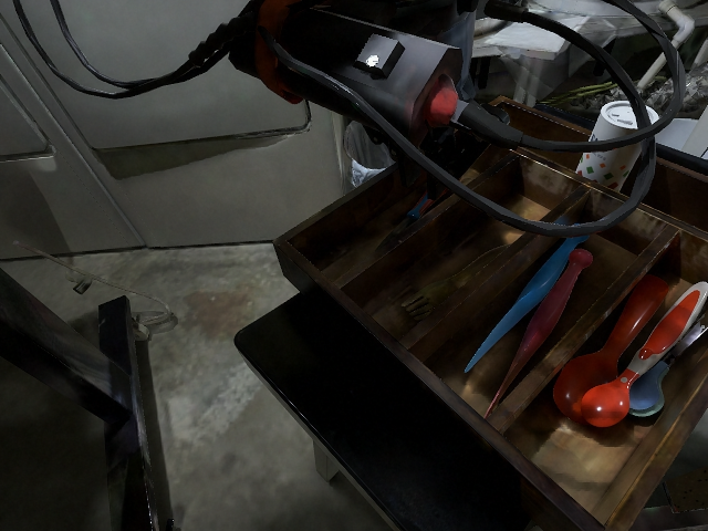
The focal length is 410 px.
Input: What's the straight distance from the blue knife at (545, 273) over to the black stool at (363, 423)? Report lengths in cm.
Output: 18.8 centimeters
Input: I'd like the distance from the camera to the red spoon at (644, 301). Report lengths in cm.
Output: 30.9 centimeters
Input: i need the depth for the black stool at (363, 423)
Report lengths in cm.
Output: 28.0 centimeters
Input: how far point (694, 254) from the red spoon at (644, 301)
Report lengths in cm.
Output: 5.5 centimeters
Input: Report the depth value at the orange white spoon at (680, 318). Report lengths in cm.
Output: 29.9 centimeters
